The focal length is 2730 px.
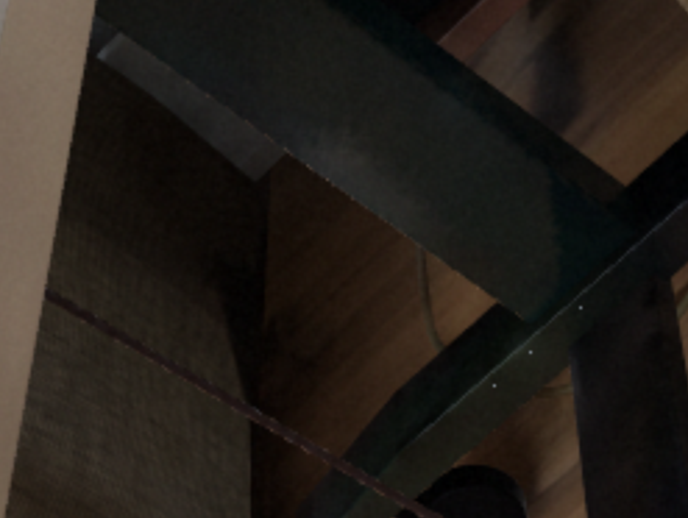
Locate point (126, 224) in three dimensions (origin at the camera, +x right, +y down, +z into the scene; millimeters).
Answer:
(-185, -30, 2342)

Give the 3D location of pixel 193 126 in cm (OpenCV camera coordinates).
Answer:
(-14.6, -12.8, 265.6)

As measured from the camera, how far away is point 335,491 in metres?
1.891

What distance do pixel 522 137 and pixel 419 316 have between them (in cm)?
55.0

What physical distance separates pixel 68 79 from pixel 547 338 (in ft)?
3.127

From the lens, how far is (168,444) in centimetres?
217.1

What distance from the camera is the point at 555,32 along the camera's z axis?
2.332 metres

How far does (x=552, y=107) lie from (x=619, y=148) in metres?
0.150

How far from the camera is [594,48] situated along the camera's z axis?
2.252 m

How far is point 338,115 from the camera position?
66.10 inches

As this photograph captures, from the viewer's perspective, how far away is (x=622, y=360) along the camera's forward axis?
1.704 metres

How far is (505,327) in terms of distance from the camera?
70.89 inches

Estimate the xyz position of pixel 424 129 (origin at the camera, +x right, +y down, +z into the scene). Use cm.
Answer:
(5.0, -8.0, 168.5)

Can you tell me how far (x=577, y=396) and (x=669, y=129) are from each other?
0.403 m

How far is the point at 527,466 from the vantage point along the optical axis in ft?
6.412

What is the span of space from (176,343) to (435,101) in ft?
2.169

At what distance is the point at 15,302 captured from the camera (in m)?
0.748

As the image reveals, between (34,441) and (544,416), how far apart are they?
381 millimetres
